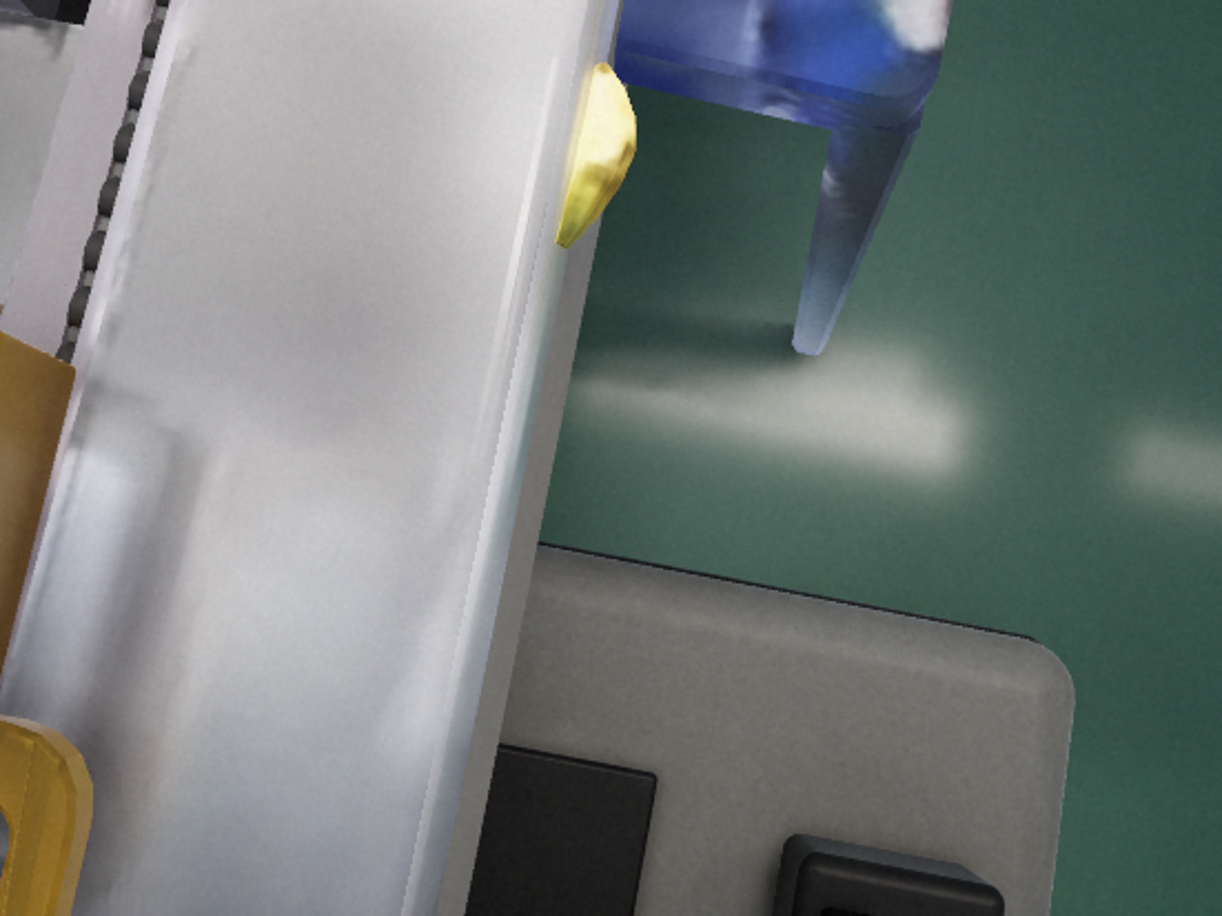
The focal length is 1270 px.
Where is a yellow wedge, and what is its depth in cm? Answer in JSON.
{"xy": [588, 198], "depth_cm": 34.6}
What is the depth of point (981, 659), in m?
0.887
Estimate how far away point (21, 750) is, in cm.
27.2
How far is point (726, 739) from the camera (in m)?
0.867
